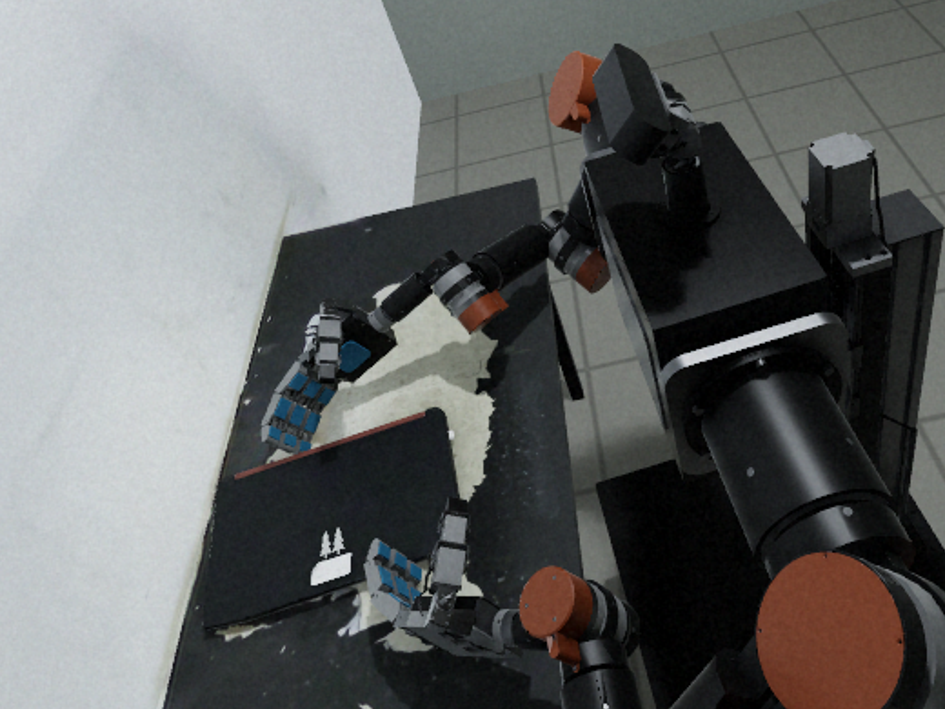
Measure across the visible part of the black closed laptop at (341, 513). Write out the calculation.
Real size: about 39.9 cm
Edge pixels: (209, 558), (456, 475)
Size in the image = sqrt((456 - 209)^2 + (558 - 475)^2) = 261 px
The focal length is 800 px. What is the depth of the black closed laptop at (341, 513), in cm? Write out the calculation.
Distance from the camera = focal length * real size / size in the image = 800 * 39.9 / 261 = 122.3 cm
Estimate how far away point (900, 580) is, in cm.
60.0
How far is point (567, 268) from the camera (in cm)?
146.0
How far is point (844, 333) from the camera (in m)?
0.78
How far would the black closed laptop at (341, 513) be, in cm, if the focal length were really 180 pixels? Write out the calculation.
Distance from the camera = focal length * real size / size in the image = 180 * 39.9 / 261 = 27.5 cm
